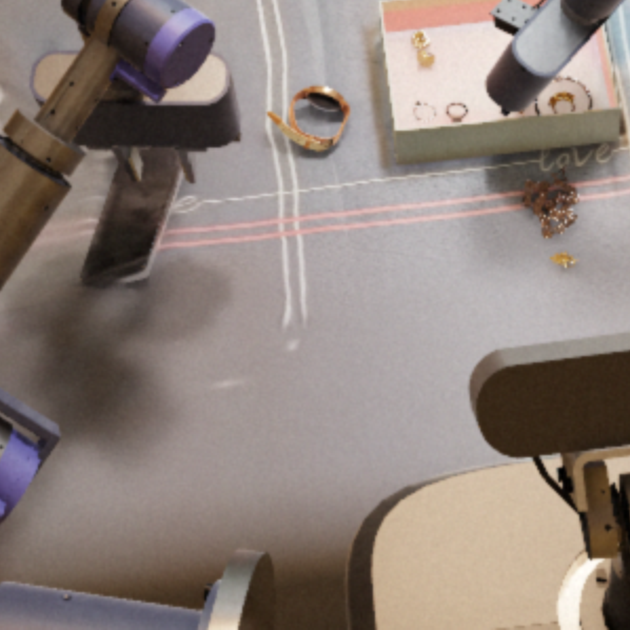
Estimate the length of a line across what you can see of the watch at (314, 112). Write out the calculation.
Actual span: about 6.3 cm
Endpoints: (288, 138), (337, 90)
Span in pixels = sqrt((337 - 288)^2 + (138 - 90)^2) = 69 px
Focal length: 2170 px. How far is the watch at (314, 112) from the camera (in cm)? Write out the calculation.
Depth = focal length * actual span / span in pixels = 2170 * 6.3 / 69 = 198.1 cm
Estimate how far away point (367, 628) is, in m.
1.093
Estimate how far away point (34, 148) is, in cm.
156.0
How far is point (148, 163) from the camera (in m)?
2.008
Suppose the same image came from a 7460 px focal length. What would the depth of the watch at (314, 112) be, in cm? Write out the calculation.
Depth = focal length * actual span / span in pixels = 7460 * 6.3 / 69 = 681.1 cm
